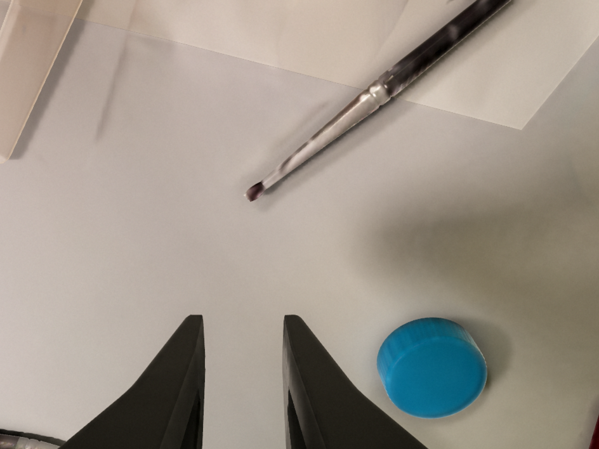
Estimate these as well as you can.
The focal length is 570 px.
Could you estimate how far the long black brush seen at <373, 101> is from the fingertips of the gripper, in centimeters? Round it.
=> 7
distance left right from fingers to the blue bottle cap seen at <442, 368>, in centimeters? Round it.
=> 6 to the right
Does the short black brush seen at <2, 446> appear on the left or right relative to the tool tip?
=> left
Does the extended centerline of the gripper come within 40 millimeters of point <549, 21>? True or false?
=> False
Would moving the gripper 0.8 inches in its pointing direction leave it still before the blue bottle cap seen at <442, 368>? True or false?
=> True
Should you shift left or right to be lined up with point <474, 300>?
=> right
